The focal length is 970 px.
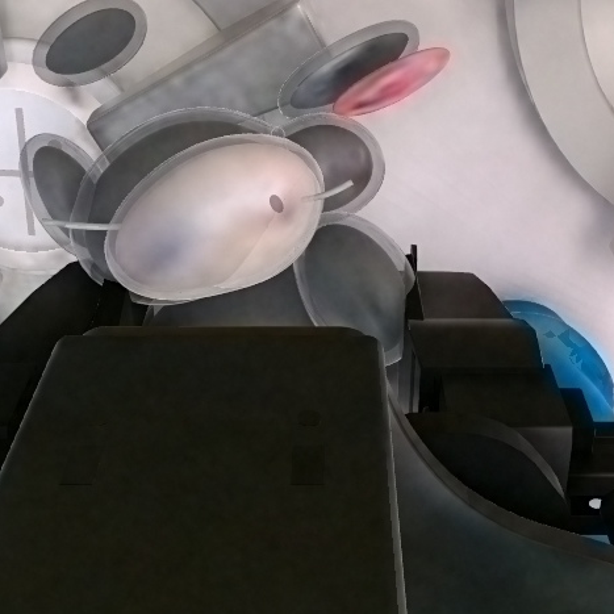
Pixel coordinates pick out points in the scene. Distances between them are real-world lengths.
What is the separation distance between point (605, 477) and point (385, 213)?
0.11 m

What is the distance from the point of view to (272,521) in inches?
2.52

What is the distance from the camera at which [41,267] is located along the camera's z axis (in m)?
0.21

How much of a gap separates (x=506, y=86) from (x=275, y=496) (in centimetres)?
15.4

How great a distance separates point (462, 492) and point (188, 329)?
1.20 inches

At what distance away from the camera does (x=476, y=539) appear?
95mm

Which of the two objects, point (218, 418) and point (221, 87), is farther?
point (221, 87)

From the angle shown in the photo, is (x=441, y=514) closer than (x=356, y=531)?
No

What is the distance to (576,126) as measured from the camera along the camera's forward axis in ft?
0.64

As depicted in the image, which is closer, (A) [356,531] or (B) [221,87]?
(A) [356,531]

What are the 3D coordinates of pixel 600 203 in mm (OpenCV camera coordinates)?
(66, -23, 216)

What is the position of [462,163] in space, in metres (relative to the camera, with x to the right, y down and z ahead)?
(0.034, -0.031, 0.211)

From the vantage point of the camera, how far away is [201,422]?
0.238 feet

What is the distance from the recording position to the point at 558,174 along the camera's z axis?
0.21 m

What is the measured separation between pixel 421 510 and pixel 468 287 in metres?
0.06

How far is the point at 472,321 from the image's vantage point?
0.418 ft

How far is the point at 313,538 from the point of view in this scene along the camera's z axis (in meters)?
0.06
